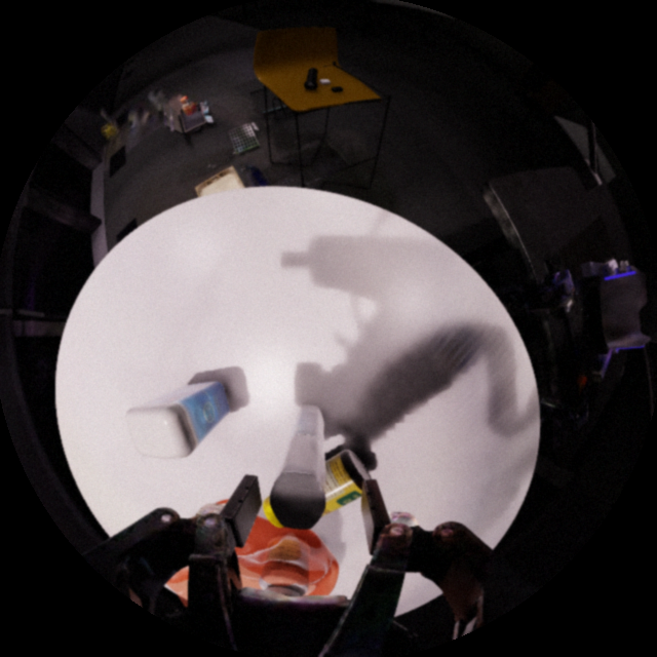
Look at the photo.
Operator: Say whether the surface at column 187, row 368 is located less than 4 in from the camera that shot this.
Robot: No.
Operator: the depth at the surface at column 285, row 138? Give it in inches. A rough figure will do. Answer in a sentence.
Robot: The surface at column 285, row 138 appears at a camera distance of 50 in.
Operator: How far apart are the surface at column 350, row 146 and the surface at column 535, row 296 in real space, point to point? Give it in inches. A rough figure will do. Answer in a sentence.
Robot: As the crow flies, the surface at column 350, row 146 to the surface at column 535, row 296 is 64 in.
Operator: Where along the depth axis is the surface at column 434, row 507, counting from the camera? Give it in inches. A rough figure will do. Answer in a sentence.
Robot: The surface at column 434, row 507 sits 8 in from the camera.
